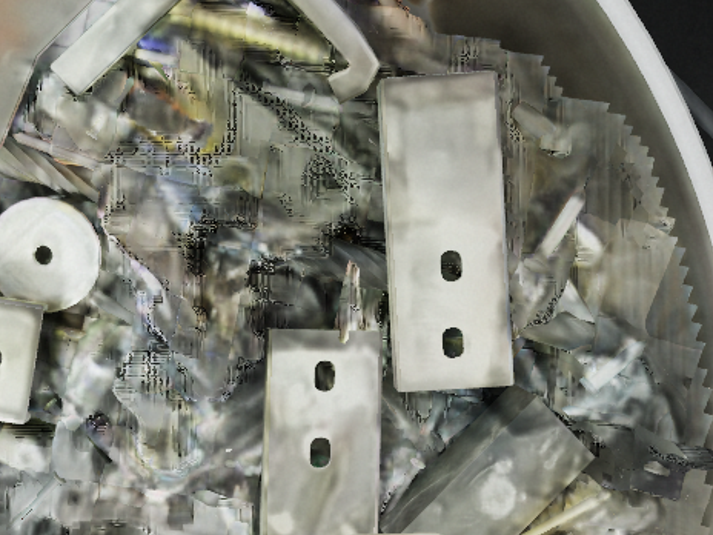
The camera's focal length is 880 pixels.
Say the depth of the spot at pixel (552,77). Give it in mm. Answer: 158
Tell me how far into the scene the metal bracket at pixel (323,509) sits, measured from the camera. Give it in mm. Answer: 152
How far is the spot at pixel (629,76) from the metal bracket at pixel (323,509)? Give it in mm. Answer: 89
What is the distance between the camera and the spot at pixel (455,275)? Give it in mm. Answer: 167
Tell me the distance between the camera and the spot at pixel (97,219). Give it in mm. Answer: 151
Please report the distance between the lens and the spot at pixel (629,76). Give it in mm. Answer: 149
